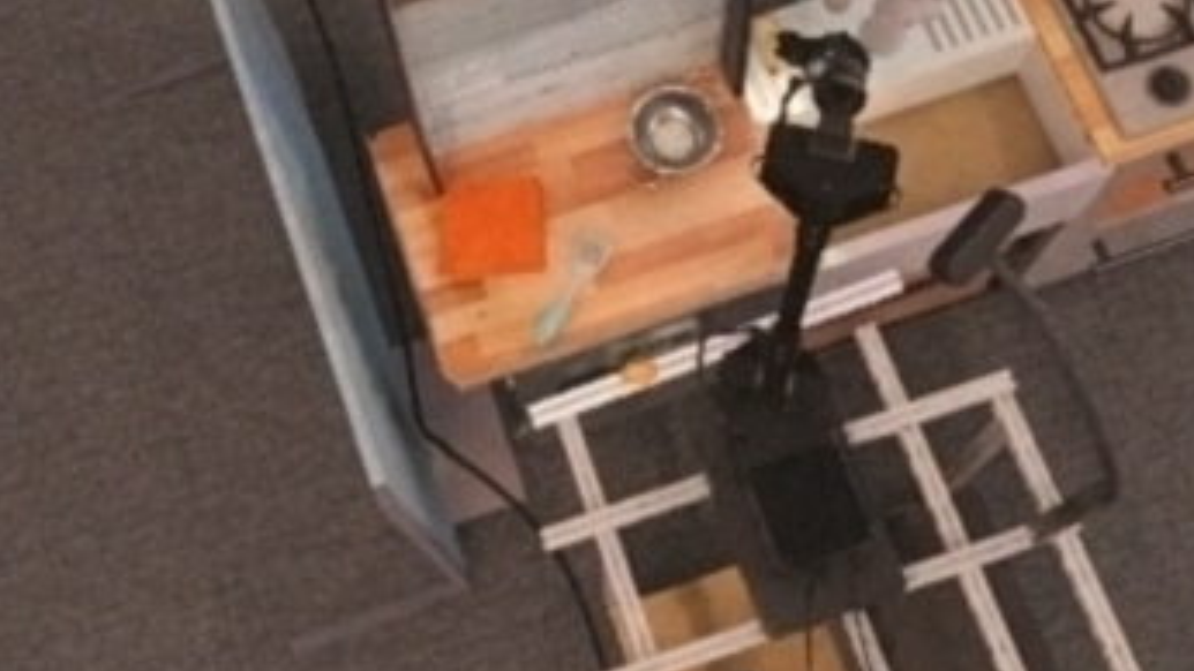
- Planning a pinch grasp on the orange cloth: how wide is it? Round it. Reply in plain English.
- It's about 0.1 m across.
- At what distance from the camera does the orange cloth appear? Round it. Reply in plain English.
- Depth: 1.7 m.
